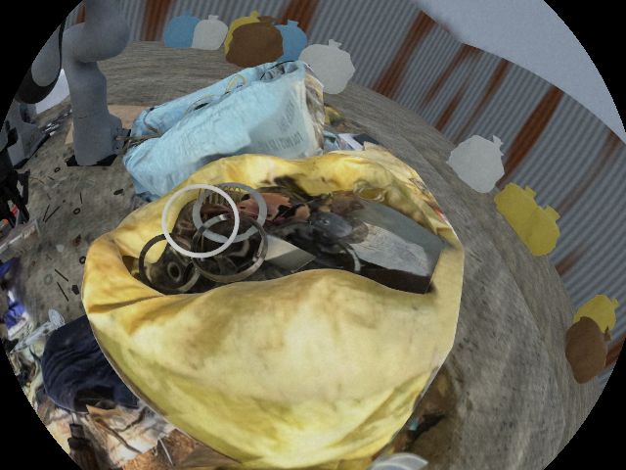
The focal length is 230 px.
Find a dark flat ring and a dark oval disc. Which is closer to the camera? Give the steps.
Dark flat ring: at (150, 243), depth ≈ 18.9 cm
Dark oval disc: at (344, 228), depth ≈ 28.8 cm
Compare the depths: 18.9 < 28.8
Closer to the camera: dark flat ring
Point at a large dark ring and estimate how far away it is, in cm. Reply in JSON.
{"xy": [199, 265], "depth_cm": 19.3}
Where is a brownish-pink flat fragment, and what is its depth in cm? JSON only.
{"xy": [278, 202], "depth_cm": 29.3}
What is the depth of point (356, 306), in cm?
14.8
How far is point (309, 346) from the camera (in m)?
0.13
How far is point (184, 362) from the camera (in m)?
0.10
